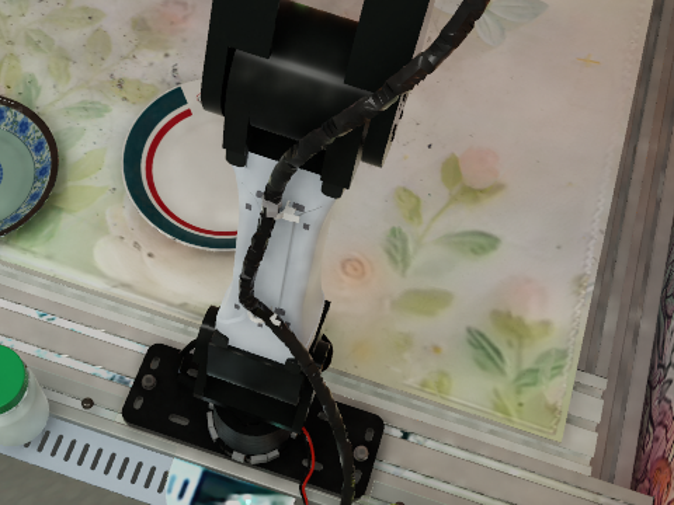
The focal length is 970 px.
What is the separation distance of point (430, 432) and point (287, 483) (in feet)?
0.401

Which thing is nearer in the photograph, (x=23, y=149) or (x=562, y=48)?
(x=23, y=149)

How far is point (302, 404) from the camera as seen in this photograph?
67.1 centimetres

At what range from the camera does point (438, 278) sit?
33.05 inches

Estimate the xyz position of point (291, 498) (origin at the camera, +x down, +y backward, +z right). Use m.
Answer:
(0.190, -0.746, -0.035)

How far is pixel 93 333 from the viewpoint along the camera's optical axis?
79.3 centimetres

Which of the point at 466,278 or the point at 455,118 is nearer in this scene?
the point at 466,278

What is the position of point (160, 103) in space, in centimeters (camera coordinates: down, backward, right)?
(-13.5, -86.9, -15.9)

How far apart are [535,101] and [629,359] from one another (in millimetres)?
258

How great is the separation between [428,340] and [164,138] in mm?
297

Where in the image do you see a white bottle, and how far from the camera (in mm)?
[31, 415], 699 mm

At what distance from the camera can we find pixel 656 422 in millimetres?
827

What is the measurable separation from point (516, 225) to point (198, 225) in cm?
28.2

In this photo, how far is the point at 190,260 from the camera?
0.823m

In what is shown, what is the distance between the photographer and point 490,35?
0.967 meters

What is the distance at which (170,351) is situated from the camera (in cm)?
77.7

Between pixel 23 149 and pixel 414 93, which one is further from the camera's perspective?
pixel 414 93

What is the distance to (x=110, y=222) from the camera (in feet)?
2.727
